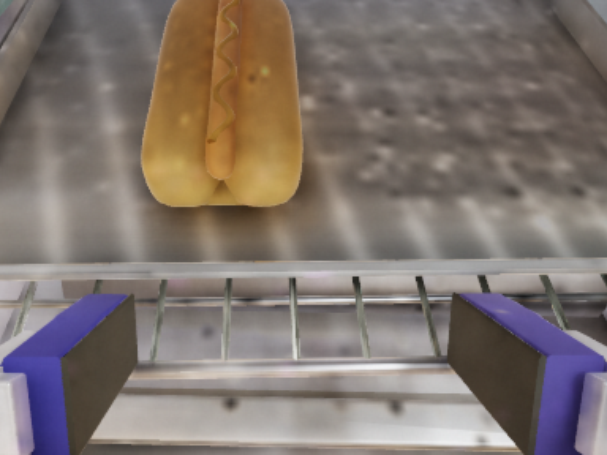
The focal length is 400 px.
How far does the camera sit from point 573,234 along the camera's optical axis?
5.35 inches

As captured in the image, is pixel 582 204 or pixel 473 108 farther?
pixel 473 108

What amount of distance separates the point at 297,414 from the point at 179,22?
0.160 metres

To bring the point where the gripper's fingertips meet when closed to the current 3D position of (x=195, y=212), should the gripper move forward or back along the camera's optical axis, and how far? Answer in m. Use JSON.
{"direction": "forward", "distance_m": 0.025}

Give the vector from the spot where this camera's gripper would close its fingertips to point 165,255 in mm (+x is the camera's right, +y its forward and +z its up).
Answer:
(-39, 15, 17)

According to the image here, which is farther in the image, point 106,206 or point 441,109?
point 441,109

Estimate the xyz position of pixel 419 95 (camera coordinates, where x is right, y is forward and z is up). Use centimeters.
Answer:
(4.7, 16.9, 5.4)

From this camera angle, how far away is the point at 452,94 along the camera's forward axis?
171 mm

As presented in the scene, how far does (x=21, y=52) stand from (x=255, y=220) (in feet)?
0.408

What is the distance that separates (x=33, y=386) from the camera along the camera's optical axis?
6.6cm

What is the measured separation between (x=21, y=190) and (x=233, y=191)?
73 mm

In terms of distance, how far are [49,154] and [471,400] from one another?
192 mm

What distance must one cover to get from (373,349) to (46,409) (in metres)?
0.144

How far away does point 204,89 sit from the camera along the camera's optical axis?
0.128 metres

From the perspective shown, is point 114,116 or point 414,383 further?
point 414,383

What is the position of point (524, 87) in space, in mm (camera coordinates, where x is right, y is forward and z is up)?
(91, 176, 58)

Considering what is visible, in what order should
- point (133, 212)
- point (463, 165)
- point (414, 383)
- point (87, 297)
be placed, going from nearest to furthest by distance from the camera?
1. point (87, 297)
2. point (133, 212)
3. point (463, 165)
4. point (414, 383)

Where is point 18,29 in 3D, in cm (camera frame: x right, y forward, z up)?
(-11.7, 15.7, 8.1)

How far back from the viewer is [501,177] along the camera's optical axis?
14.7cm

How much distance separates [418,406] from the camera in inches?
6.68

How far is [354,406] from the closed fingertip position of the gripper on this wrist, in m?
0.083

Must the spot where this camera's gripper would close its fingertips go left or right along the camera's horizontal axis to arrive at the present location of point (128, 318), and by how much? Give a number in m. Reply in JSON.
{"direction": "left", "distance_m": 0.039}

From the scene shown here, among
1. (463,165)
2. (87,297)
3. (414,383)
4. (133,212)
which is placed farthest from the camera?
(414,383)

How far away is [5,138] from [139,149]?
50 mm

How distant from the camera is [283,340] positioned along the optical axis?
0.612 feet

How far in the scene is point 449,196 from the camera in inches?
5.54

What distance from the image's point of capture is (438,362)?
4.31 inches
